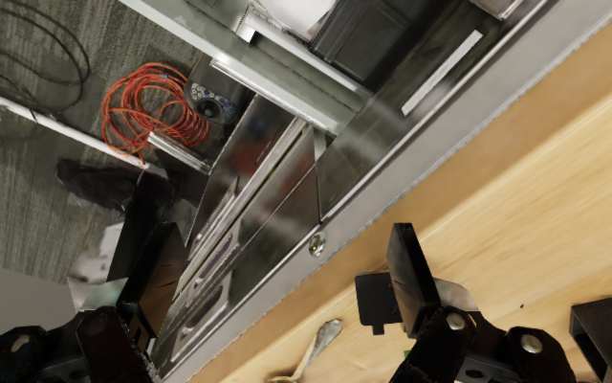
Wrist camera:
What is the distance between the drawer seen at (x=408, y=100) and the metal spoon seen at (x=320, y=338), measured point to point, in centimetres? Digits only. 19.2
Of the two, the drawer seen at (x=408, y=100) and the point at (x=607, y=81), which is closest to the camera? point at (x=607, y=81)
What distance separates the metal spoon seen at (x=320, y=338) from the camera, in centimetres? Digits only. 25.6
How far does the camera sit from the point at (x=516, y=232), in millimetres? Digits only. 183
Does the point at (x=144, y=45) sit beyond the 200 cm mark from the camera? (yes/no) No.
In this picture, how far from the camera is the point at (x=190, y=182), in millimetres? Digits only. 1378
